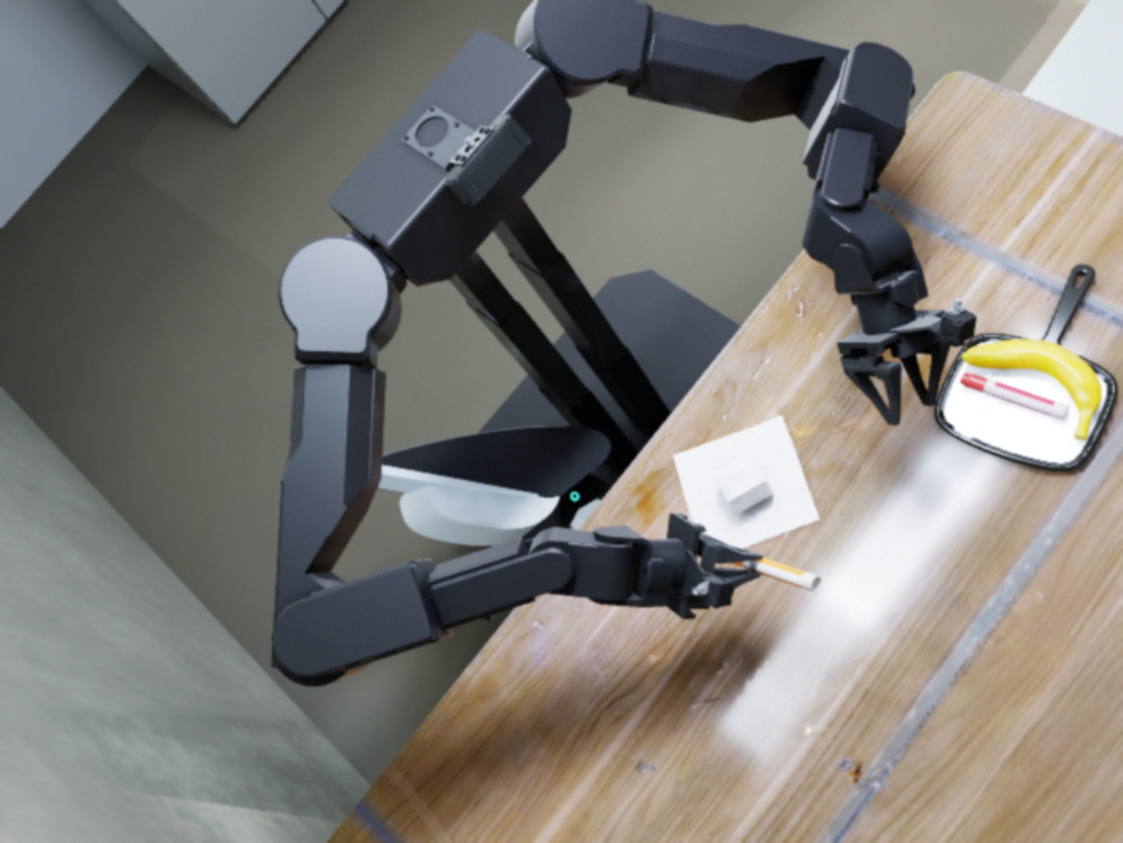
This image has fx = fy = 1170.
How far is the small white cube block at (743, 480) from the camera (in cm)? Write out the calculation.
Physical size ~ 5.3 cm
Edge pixels: (722, 493), (760, 471)
Apparent size = sqrt((760 - 722)**2 + (493 - 471)**2) = 44 px
Distance from the camera = focal length * physical size / apparent size = 1170 * 5.3 / 44 = 140.9 cm
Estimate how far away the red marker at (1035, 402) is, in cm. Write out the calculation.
Physical size ~ 9.6 cm
Edge pixels: (984, 385), (1067, 413)
Apparent size = sqrt((1067 - 984)**2 + (413 - 385)**2) = 88 px
Distance from the camera = focal length * physical size / apparent size = 1170 * 9.6 / 88 = 127.6 cm
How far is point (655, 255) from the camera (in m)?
2.693
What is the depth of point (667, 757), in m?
1.372
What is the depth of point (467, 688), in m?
1.491
